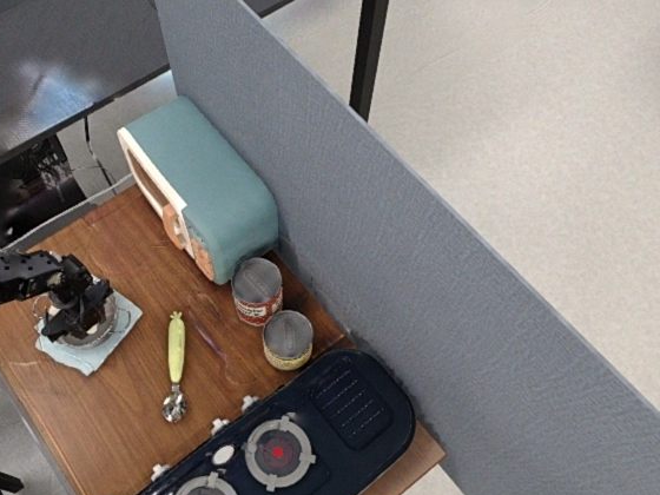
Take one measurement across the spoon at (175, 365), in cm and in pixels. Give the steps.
Real span ≈ 15.3 cm
Endpoints: (175, 311), (175, 421)
Span in the image = 421 - 311 = 110 px
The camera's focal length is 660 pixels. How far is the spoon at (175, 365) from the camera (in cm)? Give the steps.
Depth = focal length · real span / span in the image = 660 · 15.3 / 110 = 91.8 cm
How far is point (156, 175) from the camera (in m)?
0.845
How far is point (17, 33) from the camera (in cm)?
108.0
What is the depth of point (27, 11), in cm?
110.0
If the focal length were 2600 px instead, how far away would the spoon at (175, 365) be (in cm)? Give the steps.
Depth = focal length · real span / span in the image = 2600 · 15.3 / 110 = 361.6 cm
